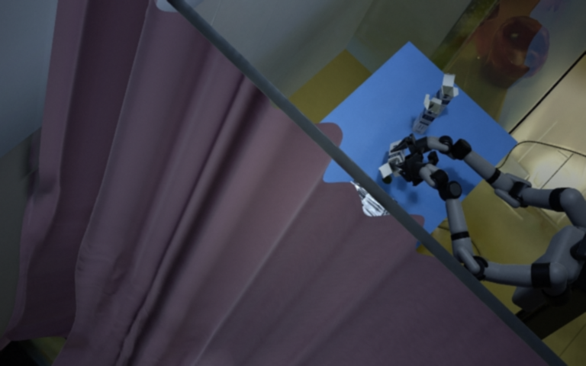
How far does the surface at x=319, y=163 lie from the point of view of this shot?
Close to 2.32 m.
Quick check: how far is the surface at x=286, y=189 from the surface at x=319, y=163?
0.17 m or so.
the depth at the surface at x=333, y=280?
Depth: 2.47 m.
